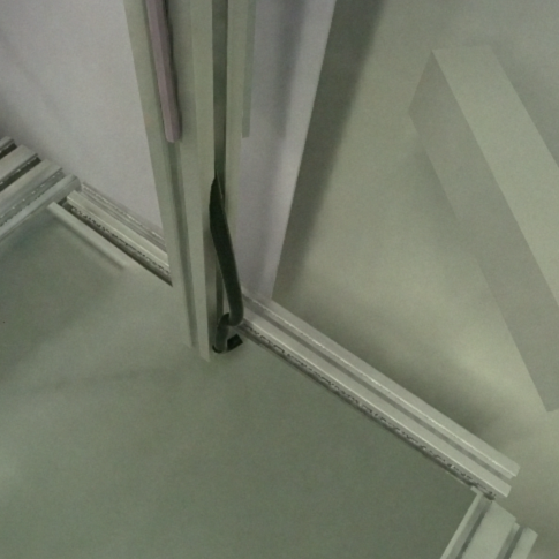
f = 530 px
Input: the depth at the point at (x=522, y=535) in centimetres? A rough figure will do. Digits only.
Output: 40
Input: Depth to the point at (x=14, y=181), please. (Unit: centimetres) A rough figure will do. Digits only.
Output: 51
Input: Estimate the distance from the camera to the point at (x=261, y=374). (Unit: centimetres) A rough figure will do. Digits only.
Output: 43
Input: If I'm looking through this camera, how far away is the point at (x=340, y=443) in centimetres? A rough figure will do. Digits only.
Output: 41
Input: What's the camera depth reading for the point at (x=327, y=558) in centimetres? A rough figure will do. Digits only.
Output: 37
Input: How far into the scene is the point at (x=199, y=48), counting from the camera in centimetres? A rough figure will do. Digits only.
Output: 18
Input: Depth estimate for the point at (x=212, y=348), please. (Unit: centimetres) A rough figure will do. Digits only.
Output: 41
